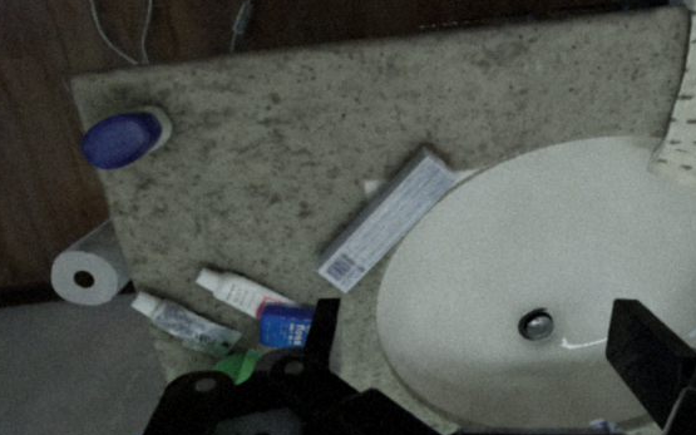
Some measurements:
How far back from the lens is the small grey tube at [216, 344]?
about 503 millimetres
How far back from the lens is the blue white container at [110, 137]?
about 388 millimetres
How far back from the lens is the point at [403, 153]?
about 434 millimetres
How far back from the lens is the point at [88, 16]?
about 1230 millimetres
